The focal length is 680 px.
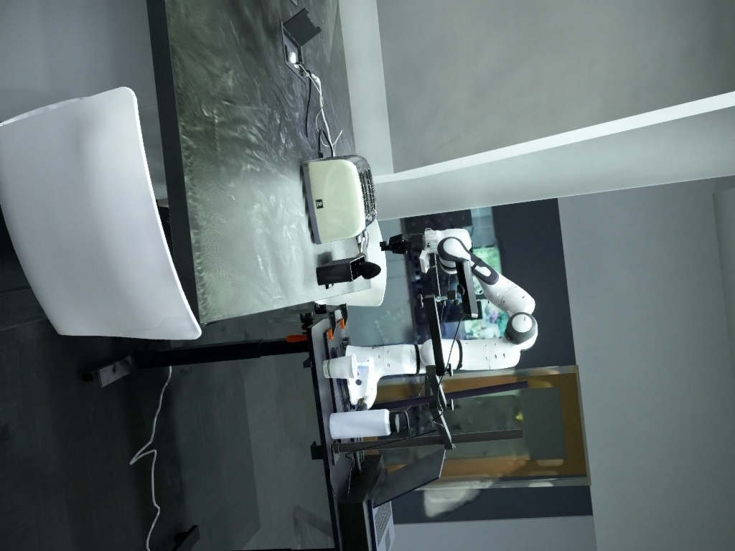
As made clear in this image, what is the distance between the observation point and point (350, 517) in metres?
2.406

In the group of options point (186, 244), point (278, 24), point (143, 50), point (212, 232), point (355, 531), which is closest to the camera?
point (186, 244)

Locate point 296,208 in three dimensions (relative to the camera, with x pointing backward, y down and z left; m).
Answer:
(-1.995, -0.196, 0.208)

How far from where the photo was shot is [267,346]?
261.9 cm

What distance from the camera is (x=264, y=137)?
1776mm

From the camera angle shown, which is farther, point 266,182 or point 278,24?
point 278,24

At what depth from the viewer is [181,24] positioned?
4.386ft

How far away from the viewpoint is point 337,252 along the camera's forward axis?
2469 mm

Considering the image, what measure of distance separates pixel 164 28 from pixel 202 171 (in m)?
0.273

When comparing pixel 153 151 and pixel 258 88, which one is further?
pixel 153 151

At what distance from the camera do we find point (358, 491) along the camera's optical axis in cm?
249.7

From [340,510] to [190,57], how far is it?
1659mm

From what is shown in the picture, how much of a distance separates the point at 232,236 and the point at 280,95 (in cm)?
64.9

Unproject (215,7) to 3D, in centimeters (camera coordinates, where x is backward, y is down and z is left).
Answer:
(-153.2, -60.0, 34.0)

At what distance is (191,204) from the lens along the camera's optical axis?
50.81 inches

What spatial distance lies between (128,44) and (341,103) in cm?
131.5

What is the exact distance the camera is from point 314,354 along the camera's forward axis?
2328mm
